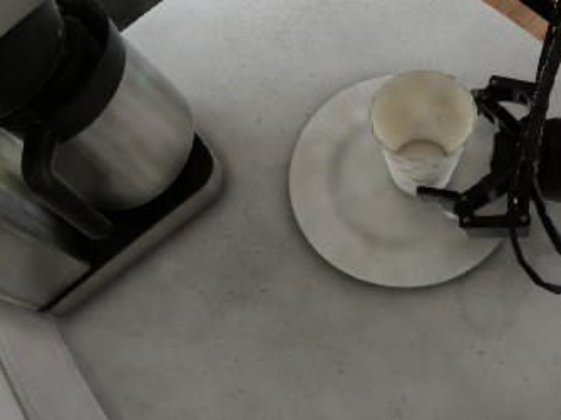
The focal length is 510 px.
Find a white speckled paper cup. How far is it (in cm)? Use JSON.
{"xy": [437, 121], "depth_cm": 47.5}
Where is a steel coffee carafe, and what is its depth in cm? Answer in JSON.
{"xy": [94, 101], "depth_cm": 35.5}
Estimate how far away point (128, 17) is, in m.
1.214
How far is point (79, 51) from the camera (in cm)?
35.2
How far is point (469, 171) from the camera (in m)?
0.494
